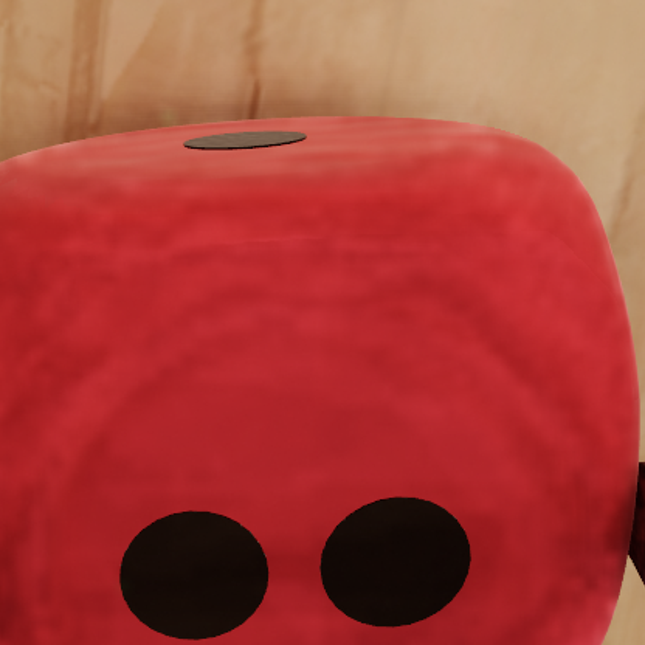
For this image, is the camera closer to the spot at [620, 96] or not, when compared with the spot at [622, 408]?
Answer: No
What's the distance to the large red die at [306, 434] from the camera position in centimetres?
Answer: ~9.7cm
Taking depth into account, what's the distance between the spot at [568, 351] and the large red die at [306, 434] in centimetres?
Answer: ~2.8cm
